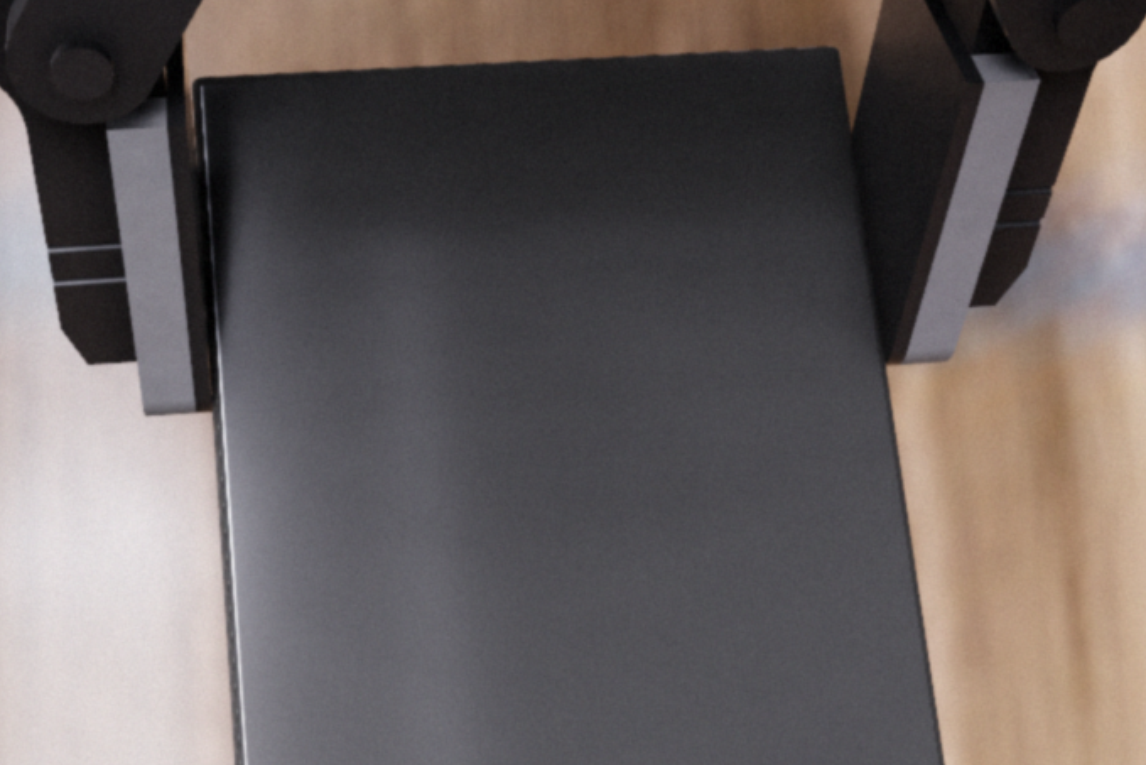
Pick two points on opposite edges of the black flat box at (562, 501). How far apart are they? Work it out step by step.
Actual size ≈ 6.7 cm
Opposite edges: (219, 524), (902, 480)
Apparent size = √((902 − 219)² + (524 − 480)²) = 684 px
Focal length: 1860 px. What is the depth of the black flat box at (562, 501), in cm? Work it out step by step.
Depth = focal length × actual size ÷ apparent size = 1860 × 6.7 ÷ 684 = 18.2 cm
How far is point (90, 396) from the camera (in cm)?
27.7
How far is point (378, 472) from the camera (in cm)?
18.0
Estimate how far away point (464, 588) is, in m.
0.178
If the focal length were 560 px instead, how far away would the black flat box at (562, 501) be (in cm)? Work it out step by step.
Depth = focal length × actual size ÷ apparent size = 560 × 6.7 ÷ 684 = 5.5 cm
